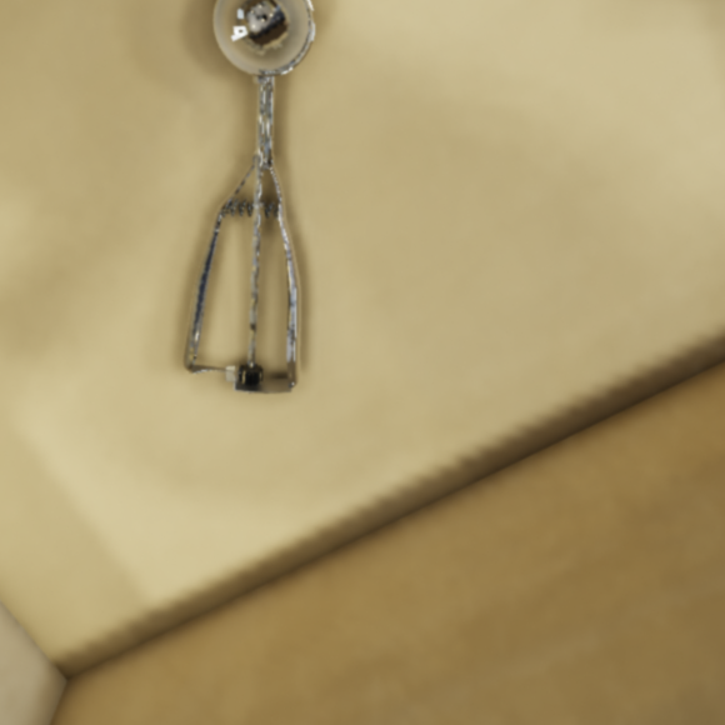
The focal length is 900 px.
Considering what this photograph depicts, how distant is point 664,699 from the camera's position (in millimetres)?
319

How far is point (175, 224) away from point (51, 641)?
27.1cm

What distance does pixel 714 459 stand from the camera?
1.390 feet

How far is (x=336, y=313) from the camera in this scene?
0.48 meters

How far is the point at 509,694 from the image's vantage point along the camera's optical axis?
358 millimetres

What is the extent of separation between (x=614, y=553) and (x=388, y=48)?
0.26 meters

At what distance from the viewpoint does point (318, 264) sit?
1.533 ft

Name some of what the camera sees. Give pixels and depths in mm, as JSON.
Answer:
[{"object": "silver scoop", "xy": [278, 38], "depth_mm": 418}]

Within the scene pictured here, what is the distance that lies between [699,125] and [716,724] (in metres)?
0.28

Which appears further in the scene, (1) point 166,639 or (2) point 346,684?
(1) point 166,639

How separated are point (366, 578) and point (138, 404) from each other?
6.14 inches

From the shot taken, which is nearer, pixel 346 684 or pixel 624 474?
pixel 346 684

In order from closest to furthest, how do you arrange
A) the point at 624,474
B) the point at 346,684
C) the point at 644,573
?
the point at 644,573, the point at 346,684, the point at 624,474

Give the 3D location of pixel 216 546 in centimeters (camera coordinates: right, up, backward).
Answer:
(-8.5, -10.8, -52.3)

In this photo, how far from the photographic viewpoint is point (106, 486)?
507mm

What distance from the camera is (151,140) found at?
44.3 cm

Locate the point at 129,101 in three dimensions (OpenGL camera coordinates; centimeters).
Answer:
(-11.2, 12.5, -43.7)

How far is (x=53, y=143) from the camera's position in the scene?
442 mm
